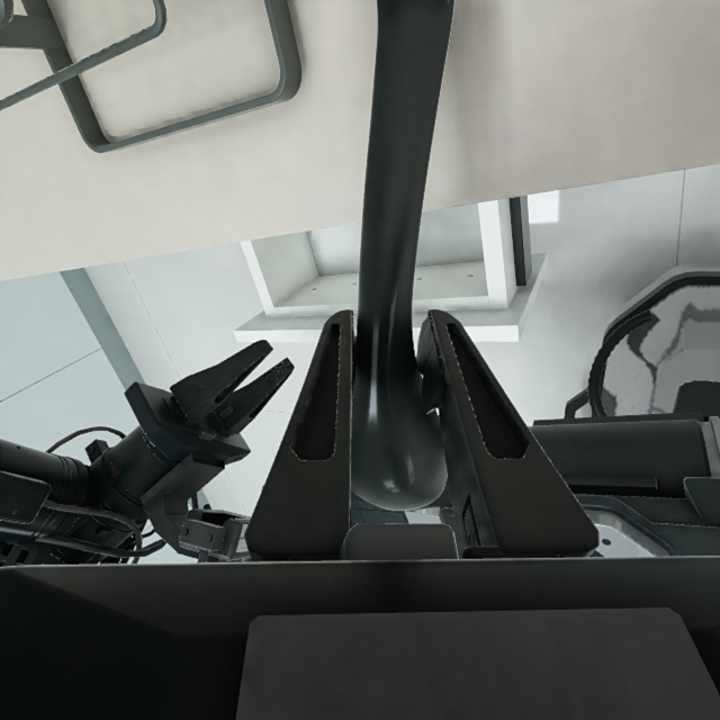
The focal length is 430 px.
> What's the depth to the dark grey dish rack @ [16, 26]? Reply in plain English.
From where the picture was taken, the dark grey dish rack @ [16, 26] is about 16.1 centimeters away.
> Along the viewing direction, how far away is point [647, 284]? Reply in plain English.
Relative to the camera, point [647, 284] sits at a depth of 83.4 centimeters.
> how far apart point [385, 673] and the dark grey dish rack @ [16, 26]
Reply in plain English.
The Euclidean distance from point [385, 673] to the dark grey dish rack @ [16, 26] measures 23.4 centimeters.
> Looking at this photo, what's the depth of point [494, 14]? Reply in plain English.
Seen from the camera, point [494, 14] lies at a depth of 11.1 centimeters.
